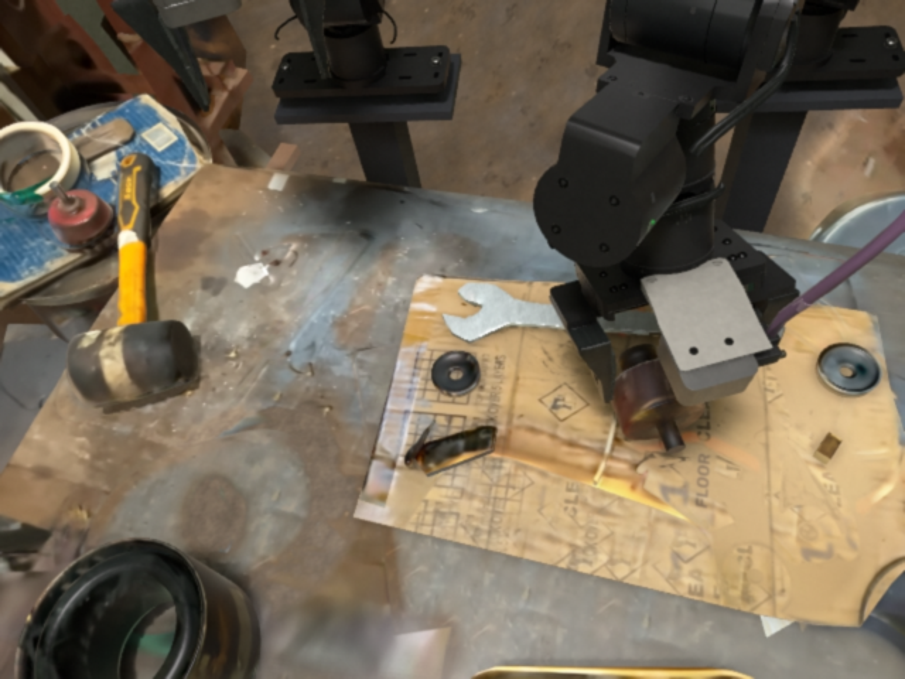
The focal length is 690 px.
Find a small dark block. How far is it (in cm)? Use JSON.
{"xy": [457, 450], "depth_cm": 55.0}
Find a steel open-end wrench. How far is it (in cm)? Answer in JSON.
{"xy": [505, 311], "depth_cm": 61.3}
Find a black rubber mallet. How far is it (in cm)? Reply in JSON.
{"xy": [157, 345], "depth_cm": 57.9}
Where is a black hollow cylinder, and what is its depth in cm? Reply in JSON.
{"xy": [98, 610], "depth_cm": 45.7}
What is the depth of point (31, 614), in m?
0.435
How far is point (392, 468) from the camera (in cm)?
55.6
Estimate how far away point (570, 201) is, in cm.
32.9
